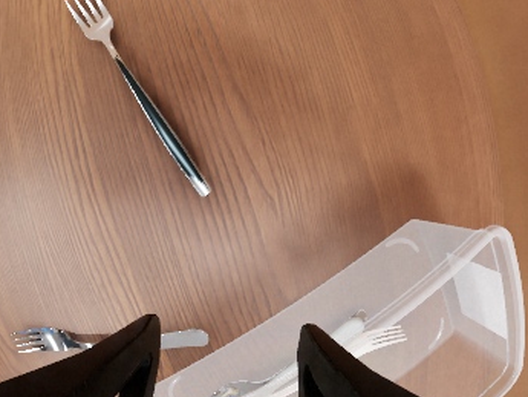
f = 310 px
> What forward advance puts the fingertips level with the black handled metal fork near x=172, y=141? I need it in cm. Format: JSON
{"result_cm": 13.3}
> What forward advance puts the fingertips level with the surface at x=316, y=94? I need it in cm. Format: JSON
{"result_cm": 15.9}
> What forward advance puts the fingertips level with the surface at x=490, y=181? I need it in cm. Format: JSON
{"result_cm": 16.9}
